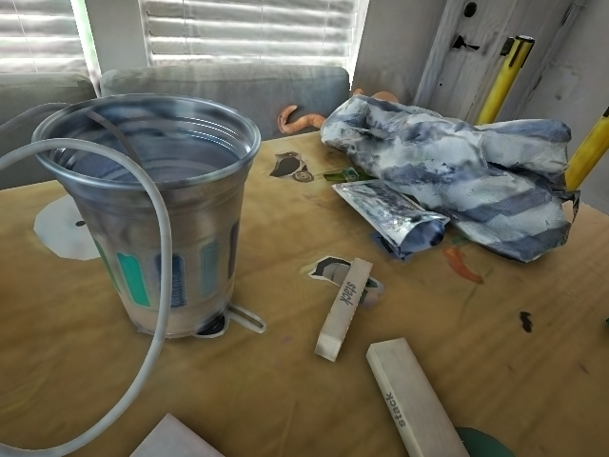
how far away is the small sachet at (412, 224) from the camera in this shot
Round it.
about 11 inches
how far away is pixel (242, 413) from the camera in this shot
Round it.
about 7 inches
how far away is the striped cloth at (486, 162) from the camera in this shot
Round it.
about 12 inches
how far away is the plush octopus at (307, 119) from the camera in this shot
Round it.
about 48 inches
